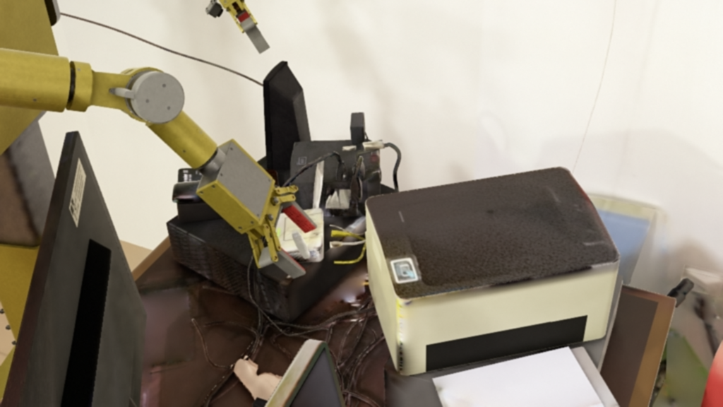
Need to know the nearer one: the black speaker seen at (278, 99) or the black monitor seen at (98, 360).

the black monitor

I want to know how far the surface at (571, 364) is from the camera. Round it.

approx. 4ft

Is the surface at (540, 234) nearer to the camera than the surface at (49, 242), or the other way round?

the surface at (49, 242)

Check whether the distance from the camera to the dark cable seen at (212, 393) is below 7.4ft. Yes or no?

yes

Guess how far the surface at (391, 266) is from the lens. Round it.

approx. 4ft

